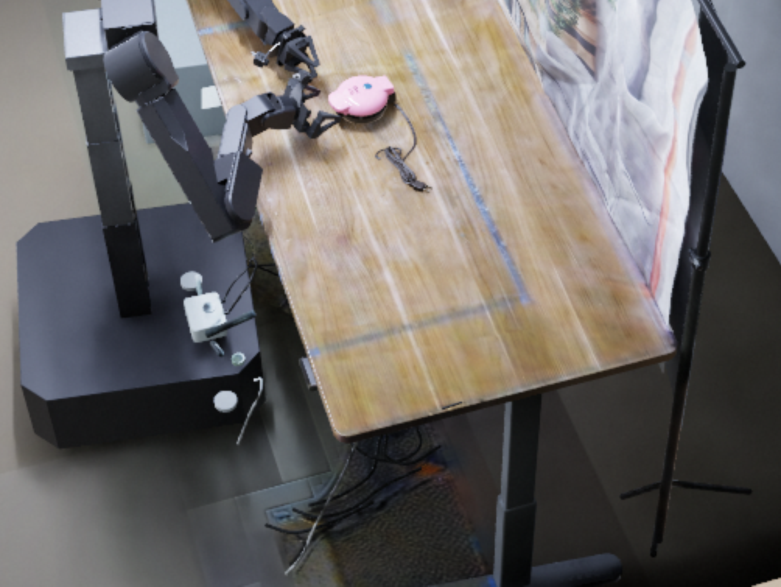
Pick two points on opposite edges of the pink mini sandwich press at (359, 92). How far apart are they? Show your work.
True size: about 12.1 cm
Edges: (347, 79), (381, 117)
Size in the image = sqrt((381 - 347)^2 + (117 - 79)^2) = 51 px
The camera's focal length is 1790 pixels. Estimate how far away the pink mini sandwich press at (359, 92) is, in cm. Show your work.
Distance from the camera = focal length * true size / size in the image = 1790 * 12.1 / 51 = 424.7 cm
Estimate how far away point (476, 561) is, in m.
4.392
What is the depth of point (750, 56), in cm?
488.7
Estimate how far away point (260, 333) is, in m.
4.895
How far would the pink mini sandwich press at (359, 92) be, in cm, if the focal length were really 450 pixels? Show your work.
Distance from the camera = focal length * true size / size in the image = 450 * 12.1 / 51 = 106.8 cm
